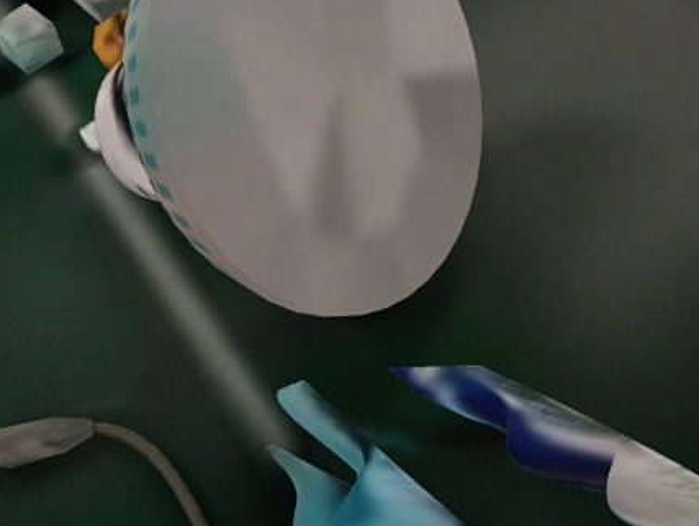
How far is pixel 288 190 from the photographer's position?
0.533 meters

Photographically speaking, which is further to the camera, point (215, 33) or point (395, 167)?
point (395, 167)

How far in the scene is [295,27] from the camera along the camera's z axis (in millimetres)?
542

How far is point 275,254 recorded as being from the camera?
0.525m

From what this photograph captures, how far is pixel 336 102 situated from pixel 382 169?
0.040m

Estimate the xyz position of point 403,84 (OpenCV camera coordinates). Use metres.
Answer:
(0.025, -0.084, 0.590)

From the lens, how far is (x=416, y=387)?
0.531 metres

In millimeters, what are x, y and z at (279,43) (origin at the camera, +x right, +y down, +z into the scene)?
(-30, -93, 535)

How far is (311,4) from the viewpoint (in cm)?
55.0

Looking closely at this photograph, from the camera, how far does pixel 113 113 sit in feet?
1.972

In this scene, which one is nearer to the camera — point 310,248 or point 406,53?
point 310,248

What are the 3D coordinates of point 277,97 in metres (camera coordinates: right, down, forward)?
(-0.030, -0.070, 0.532)

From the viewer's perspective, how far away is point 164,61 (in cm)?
49.1

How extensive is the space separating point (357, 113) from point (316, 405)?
0.132m

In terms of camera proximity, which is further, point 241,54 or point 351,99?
point 351,99

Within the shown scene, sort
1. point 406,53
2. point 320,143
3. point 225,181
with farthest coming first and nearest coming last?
point 406,53 > point 320,143 > point 225,181

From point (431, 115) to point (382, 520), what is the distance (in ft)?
0.647

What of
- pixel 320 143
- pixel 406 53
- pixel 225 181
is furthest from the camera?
pixel 406 53

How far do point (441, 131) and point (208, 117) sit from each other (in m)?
0.143

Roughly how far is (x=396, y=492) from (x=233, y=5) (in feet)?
0.689

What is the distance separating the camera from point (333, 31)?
0.559m

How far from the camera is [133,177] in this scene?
2.012 feet

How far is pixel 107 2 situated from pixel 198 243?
284mm
